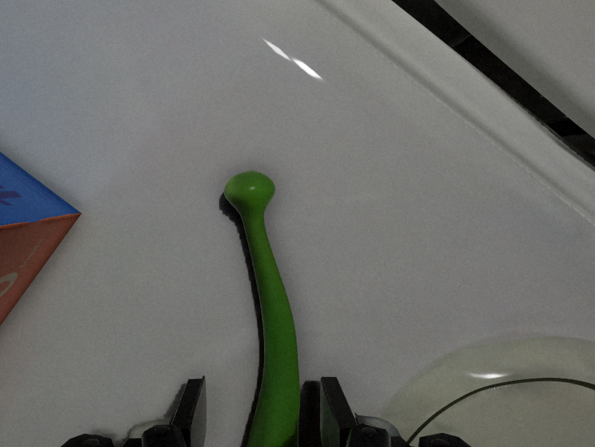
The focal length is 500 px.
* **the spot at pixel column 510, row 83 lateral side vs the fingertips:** right
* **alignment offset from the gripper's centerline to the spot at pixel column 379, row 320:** right 48mm, then up 25mm
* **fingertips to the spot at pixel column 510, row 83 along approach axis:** 188mm
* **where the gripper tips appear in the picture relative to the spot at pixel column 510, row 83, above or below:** below
